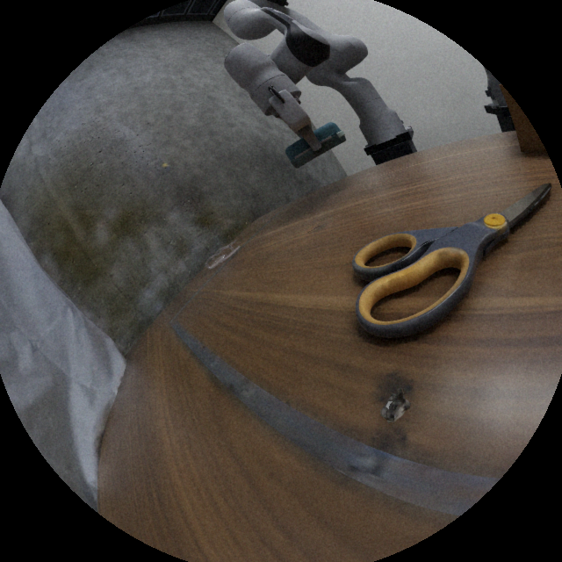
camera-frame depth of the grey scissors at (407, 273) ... 9.3 cm
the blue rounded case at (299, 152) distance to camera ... 32.1 cm
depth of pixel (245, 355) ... 14.7 cm
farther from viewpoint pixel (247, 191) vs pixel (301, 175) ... pixel (301, 175)
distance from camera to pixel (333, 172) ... 111.4 cm
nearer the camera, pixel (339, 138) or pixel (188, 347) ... pixel (188, 347)
